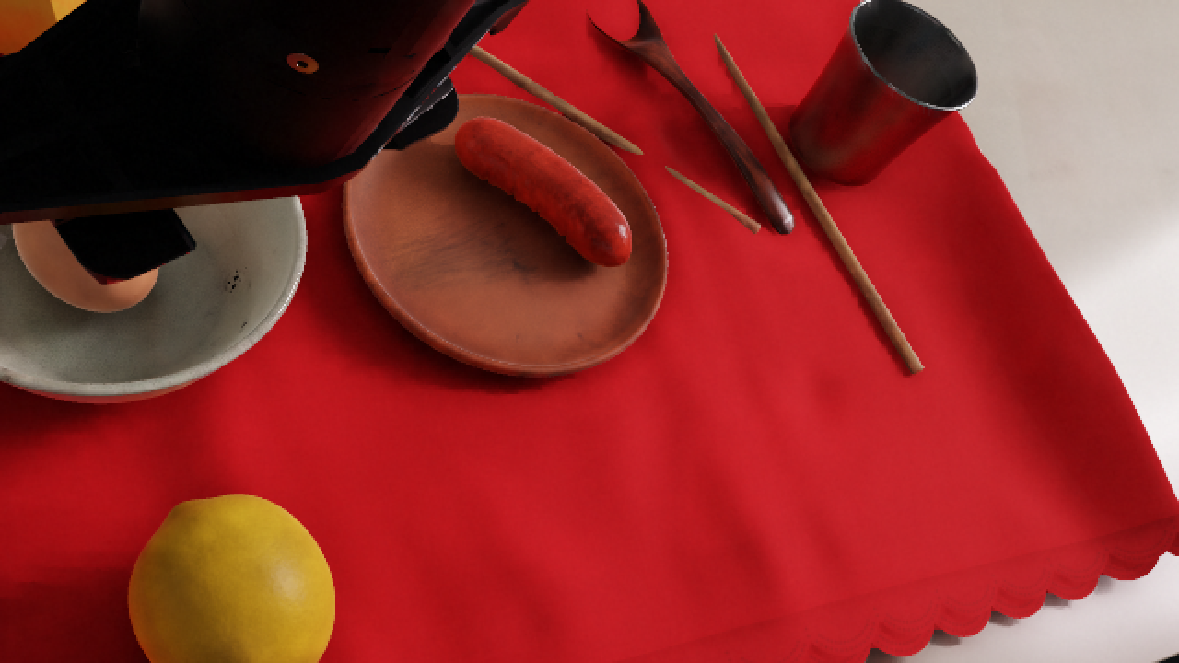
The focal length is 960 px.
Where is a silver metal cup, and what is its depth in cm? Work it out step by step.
Pixel: (853, 131)
Endpoints: (794, 148), (947, 27)
Span in pixels = √((947 − 794)² + (148 − 27)²) = 195 px
Physical span ≈ 10.2 cm
Depth = focal length × physical span ÷ span in pixels = 960 × 10.2 ÷ 195 = 50.2 cm
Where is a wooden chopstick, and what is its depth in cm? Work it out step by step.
Pixel: (870, 297)
Endpoints: (713, 35), (919, 373)
Span in pixels = √((919 − 713)² + (373 − 35)²) = 396 px
Physical span ≈ 22.8 cm
Depth = focal length × physical span ÷ span in pixels = 960 × 22.8 ÷ 396 = 55.3 cm
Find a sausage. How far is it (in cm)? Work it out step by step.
Pixel: (535, 172)
Endpoints: (462, 124), (631, 251)
Span in pixels = √((631 − 462)² + (251 − 124)²) = 211 px
Physical span ≈ 9.4 cm
Depth = focal length × physical span ÷ span in pixels = 960 × 9.4 ÷ 211 = 42.8 cm
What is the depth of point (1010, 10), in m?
0.73
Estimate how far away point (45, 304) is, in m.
0.34
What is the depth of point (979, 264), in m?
0.53
